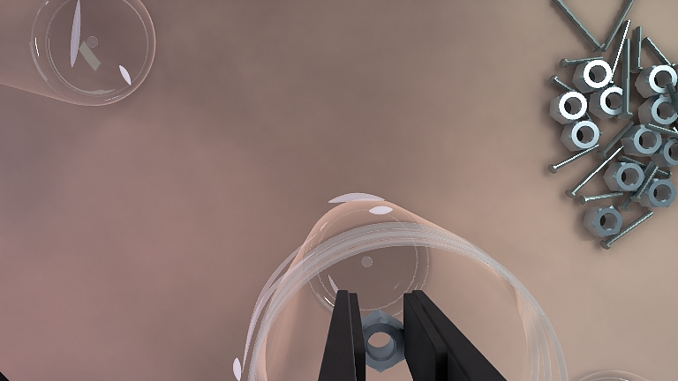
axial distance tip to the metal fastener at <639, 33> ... 9 centimetres
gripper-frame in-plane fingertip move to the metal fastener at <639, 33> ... 17 centimetres to the right and 14 centimetres up
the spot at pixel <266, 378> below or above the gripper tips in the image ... below
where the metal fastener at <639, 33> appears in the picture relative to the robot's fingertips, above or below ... above
